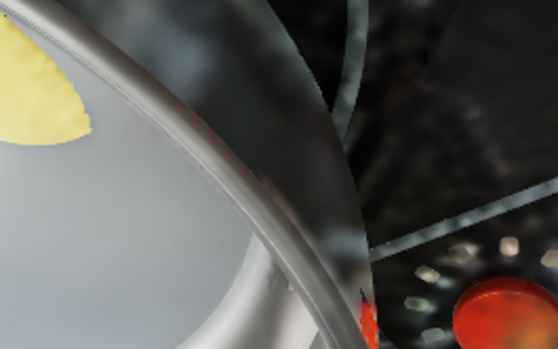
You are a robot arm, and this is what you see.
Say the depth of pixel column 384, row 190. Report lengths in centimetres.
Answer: about 16.6 cm
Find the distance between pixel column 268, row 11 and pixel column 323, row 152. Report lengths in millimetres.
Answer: about 13 mm
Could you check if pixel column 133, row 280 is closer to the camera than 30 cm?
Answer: yes
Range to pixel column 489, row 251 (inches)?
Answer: about 6.7 in
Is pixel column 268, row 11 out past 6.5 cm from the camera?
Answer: yes
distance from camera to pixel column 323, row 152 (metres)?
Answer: about 0.124 m
